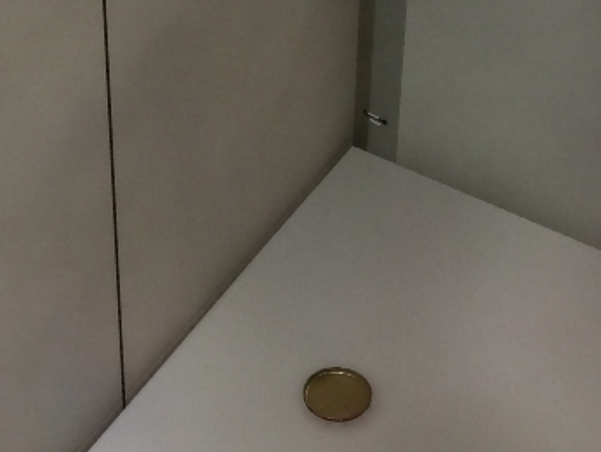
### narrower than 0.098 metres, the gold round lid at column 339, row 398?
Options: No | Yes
Yes

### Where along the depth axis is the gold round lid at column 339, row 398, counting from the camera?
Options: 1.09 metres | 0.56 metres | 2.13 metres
2.13 metres

